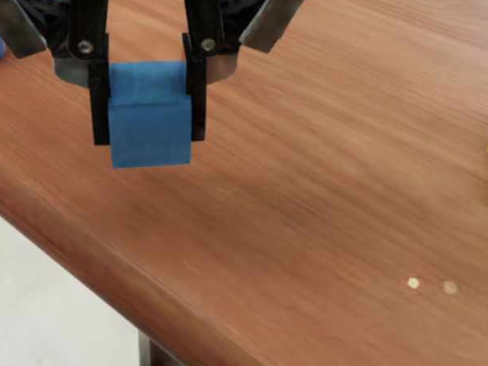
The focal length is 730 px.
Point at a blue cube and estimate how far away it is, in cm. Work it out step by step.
Location: (164, 105)
Edge pixels: (147, 61), (151, 166)
Span in pixels = √((151 − 147)² + (166 − 61)²) = 105 px
True span ≈ 4.0 cm
Depth = focal length × true span ÷ span in pixels = 730 × 4.0 ÷ 105 = 27.8 cm
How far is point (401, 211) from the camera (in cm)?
30.0
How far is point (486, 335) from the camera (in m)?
0.249
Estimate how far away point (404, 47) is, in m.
0.425
